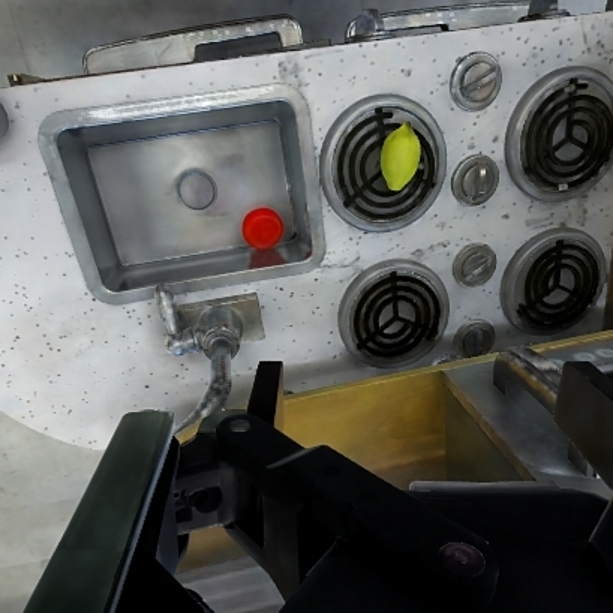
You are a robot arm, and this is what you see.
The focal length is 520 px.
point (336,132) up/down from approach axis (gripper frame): 6.7 cm up
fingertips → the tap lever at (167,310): 40.8 cm
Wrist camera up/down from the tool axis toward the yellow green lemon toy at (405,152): up
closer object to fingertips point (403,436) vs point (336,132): point (403,436)
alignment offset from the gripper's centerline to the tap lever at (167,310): 18.5 cm left and 9.8 cm down
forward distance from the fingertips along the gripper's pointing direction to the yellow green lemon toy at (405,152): 37.2 cm
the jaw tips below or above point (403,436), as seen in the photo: above
